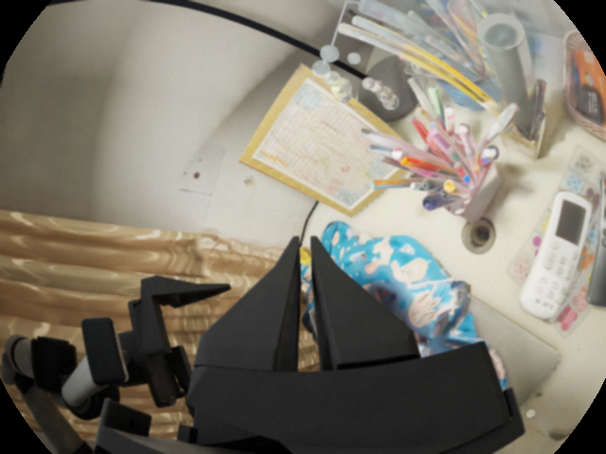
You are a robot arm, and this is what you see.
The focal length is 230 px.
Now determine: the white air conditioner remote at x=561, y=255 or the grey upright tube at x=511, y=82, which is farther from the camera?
white air conditioner remote
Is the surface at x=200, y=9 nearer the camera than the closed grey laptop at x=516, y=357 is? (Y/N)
N.
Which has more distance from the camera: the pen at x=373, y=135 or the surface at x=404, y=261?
surface at x=404, y=261
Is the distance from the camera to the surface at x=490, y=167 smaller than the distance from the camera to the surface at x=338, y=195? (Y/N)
Y.
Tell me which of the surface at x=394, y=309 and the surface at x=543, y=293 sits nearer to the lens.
surface at x=543, y=293
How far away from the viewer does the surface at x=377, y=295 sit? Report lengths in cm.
33.4
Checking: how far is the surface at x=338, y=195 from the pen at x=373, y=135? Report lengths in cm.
18.3
